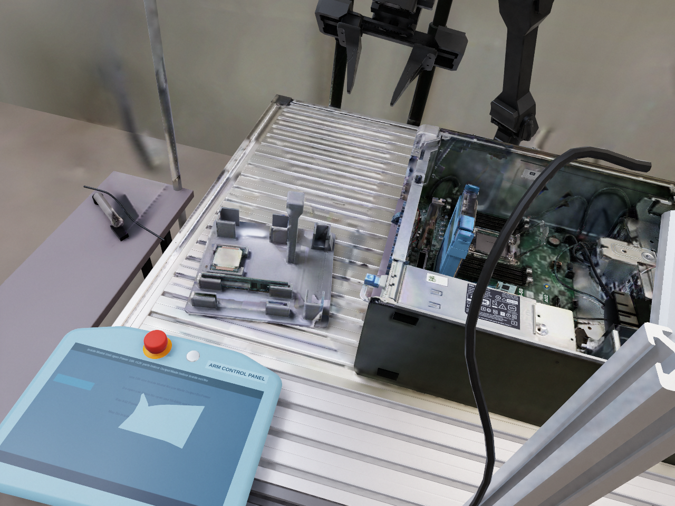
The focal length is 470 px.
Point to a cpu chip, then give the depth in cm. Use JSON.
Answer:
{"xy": [221, 262], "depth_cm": 76.1}

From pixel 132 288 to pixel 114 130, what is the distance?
949 mm

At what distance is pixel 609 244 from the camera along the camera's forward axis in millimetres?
763

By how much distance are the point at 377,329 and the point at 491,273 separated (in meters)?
0.389

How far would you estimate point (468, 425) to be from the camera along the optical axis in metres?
0.641

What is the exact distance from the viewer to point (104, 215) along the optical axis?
124.8cm

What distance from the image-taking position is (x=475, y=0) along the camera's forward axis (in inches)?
56.75

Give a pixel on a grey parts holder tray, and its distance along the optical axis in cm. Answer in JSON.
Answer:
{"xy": [300, 253], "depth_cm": 81.1}

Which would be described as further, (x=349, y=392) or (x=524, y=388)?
(x=349, y=392)

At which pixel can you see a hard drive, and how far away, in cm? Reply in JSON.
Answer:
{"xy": [461, 238], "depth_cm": 61.2}

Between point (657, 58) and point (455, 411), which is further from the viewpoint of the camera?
point (657, 58)

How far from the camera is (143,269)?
146.2 cm

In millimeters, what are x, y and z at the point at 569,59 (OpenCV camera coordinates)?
(739, -615, 1495)

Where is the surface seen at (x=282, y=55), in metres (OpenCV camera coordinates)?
(-0.200, -0.720, 1.708)

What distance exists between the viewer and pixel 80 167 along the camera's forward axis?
6.317 feet

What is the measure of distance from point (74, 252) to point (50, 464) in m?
0.751

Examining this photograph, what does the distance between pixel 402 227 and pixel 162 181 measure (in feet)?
5.054

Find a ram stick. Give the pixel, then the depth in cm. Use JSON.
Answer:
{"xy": [249, 284], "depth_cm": 73.1}

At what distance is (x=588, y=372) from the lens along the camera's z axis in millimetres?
539

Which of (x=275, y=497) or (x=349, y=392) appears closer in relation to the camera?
(x=275, y=497)

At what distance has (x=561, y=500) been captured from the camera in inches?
10.23
